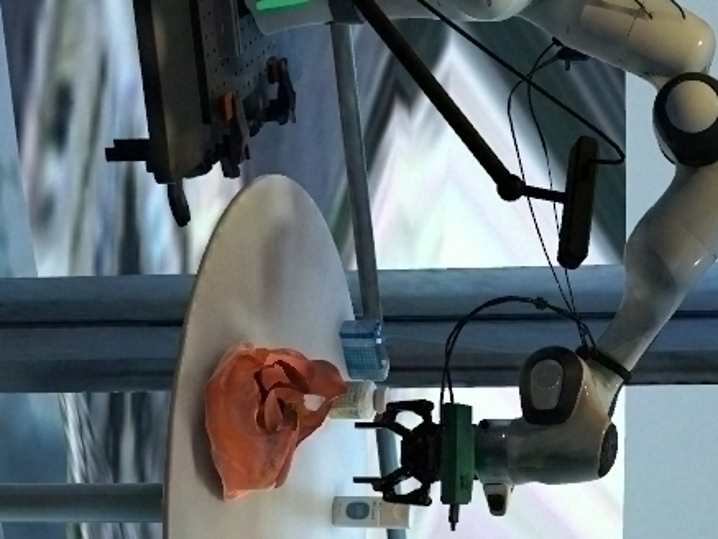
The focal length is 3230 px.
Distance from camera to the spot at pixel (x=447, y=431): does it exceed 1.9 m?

yes

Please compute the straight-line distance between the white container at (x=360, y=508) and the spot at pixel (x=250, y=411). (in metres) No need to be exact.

0.7 m

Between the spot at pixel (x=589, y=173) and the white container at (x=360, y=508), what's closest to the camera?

the spot at pixel (x=589, y=173)

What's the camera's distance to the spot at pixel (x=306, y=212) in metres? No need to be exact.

4.6 m

